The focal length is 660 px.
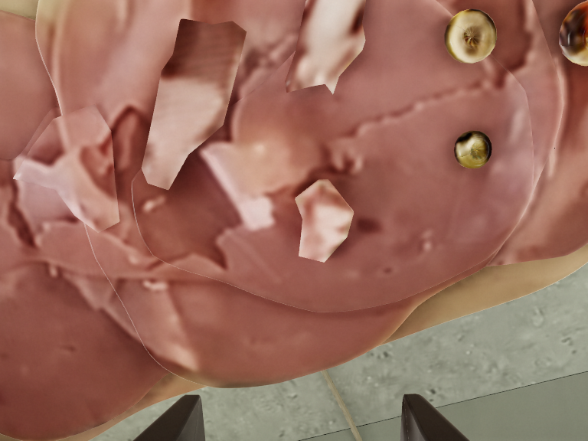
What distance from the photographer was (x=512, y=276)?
222 mm

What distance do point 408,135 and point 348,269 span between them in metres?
0.05

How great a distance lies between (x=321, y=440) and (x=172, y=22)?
133.3 centimetres

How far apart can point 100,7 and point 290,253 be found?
0.10 m

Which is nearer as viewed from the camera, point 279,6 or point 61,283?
point 279,6

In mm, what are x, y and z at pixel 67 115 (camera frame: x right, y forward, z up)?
(-70, 204, 33)

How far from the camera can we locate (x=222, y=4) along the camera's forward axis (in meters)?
0.19

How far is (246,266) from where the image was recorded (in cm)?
21.9

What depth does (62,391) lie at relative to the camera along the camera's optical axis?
24.4cm

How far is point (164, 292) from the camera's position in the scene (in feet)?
0.74

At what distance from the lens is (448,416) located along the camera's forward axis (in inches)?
54.15

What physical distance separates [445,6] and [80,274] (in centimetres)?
14.7

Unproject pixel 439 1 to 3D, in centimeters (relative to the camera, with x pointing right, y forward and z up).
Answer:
(4.2, 18.7, 6.2)

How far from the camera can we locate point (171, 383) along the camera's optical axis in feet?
0.80

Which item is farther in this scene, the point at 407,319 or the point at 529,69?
the point at 407,319

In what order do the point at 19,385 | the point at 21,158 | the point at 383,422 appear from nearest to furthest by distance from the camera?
the point at 21,158 → the point at 19,385 → the point at 383,422

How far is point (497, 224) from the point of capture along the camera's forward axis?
0.21 metres
